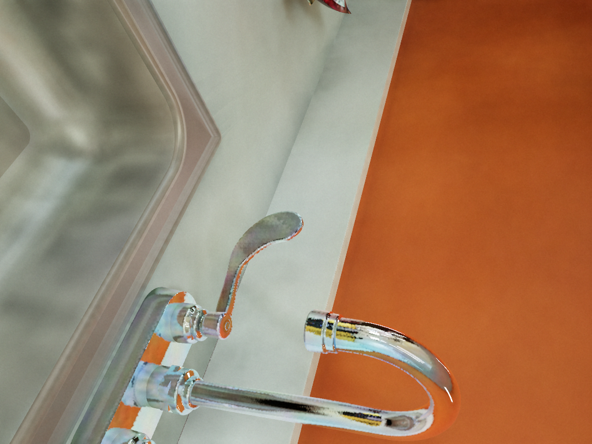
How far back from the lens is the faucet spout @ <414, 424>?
approx. 29.7 cm
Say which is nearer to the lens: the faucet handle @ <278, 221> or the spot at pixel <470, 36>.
the faucet handle @ <278, 221>
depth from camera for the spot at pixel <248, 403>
approx. 34.8 cm
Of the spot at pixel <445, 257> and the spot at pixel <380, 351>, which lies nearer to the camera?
the spot at pixel <380, 351>
